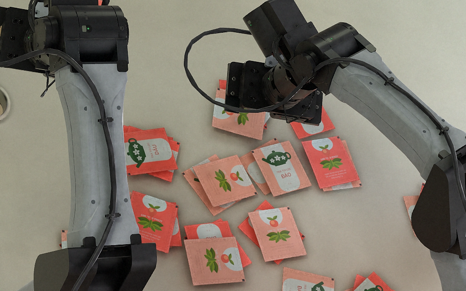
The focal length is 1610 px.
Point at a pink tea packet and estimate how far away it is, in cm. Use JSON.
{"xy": [280, 164], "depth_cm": 224.8}
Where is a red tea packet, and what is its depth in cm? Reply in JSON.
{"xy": [326, 171], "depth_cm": 227.2}
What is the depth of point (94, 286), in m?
1.607
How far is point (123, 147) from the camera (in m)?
1.580
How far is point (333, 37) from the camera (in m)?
1.974
